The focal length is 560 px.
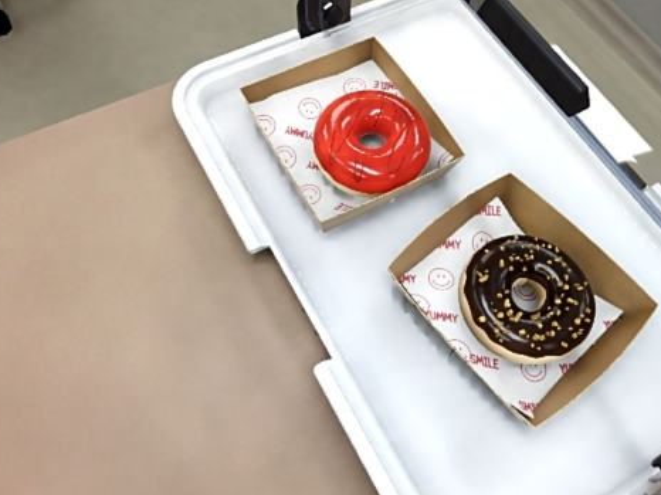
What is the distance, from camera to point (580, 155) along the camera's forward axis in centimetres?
46.4

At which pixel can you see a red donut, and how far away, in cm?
(379, 117), 44.3 cm

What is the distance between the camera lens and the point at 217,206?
17.79 inches

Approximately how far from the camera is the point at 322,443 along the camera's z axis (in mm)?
367

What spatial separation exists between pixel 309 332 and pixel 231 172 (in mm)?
139

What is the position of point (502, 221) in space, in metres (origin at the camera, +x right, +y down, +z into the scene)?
(0.133, -0.020, 0.425)

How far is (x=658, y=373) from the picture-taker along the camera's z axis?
0.380 m

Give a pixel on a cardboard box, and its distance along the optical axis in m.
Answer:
[587,370], 0.362 m

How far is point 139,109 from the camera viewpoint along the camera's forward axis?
1.631 feet

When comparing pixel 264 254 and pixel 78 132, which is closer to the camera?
pixel 264 254

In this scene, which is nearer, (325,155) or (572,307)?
(572,307)

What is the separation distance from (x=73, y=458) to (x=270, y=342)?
144mm

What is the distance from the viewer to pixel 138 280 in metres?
0.423

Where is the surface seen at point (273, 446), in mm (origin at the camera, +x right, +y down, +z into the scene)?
(-37, 131, 367)

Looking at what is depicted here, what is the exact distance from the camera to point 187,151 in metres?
0.477

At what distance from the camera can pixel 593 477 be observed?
0.350 meters

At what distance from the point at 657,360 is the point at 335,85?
332mm

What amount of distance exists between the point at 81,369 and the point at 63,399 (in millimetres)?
22

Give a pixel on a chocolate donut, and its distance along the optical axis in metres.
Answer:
(558, 277), 0.378 metres

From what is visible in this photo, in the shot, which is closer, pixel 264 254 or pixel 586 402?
pixel 586 402
